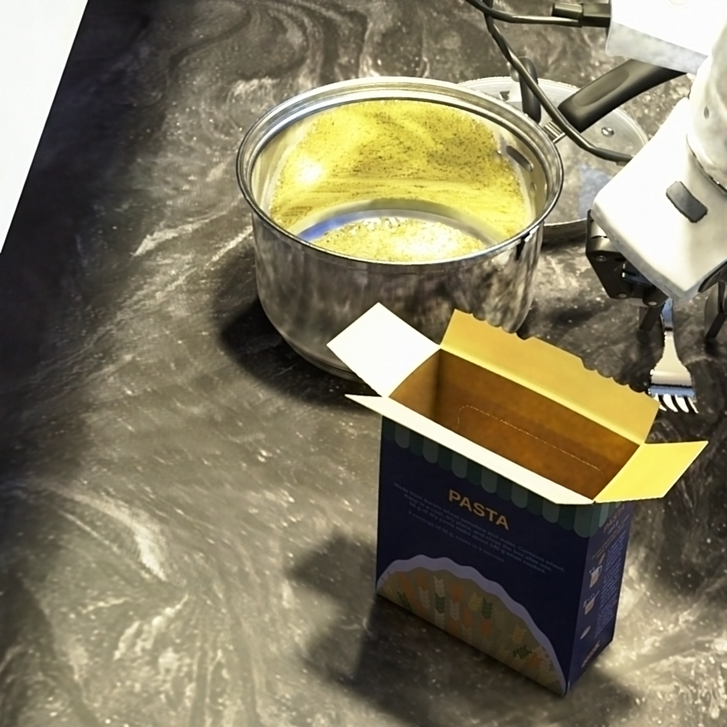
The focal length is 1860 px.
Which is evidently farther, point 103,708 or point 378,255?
point 378,255

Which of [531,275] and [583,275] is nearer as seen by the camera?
[531,275]

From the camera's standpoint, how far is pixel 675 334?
105.9cm

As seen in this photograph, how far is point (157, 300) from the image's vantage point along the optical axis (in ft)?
3.519

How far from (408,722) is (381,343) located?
173mm

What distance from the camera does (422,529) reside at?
2.803 feet

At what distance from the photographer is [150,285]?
1083 mm

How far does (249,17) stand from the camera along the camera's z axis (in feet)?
4.313

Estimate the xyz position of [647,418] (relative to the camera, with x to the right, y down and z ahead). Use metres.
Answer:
(0.123, 0.024, 0.803)

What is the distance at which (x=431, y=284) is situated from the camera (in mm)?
960

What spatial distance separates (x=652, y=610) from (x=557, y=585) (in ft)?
0.329

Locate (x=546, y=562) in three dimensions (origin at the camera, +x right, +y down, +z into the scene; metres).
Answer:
(0.080, 0.087, 0.815)

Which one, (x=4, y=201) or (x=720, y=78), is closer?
(x=4, y=201)

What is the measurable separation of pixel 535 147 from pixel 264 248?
0.538 ft

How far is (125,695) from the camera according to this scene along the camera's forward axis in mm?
854

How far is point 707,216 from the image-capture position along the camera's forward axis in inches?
33.10

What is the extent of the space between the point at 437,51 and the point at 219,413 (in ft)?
1.298
